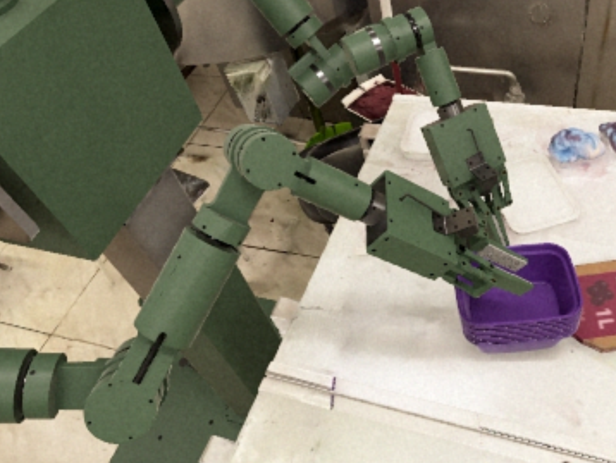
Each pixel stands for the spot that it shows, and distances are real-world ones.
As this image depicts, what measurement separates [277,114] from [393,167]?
915mm

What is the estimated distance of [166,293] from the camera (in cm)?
58.7

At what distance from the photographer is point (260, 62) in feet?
6.128

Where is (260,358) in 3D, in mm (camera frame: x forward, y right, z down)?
(1313, -95, 280)

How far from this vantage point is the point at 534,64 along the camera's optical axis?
166.9 cm

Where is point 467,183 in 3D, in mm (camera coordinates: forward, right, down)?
(797, 233, -70)

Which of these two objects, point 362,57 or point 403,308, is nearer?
point 362,57

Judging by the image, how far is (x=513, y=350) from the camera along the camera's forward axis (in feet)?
2.713

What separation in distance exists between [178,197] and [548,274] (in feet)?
1.984

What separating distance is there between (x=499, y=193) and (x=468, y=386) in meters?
0.291

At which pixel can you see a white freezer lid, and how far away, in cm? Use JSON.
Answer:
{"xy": [427, 360], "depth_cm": 87.2}

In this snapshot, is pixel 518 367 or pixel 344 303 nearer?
pixel 518 367

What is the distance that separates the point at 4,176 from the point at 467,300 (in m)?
0.614

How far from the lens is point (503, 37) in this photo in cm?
163.8

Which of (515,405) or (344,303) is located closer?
(515,405)

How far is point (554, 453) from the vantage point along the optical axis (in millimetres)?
740

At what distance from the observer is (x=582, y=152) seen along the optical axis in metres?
1.021

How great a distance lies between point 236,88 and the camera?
1960mm
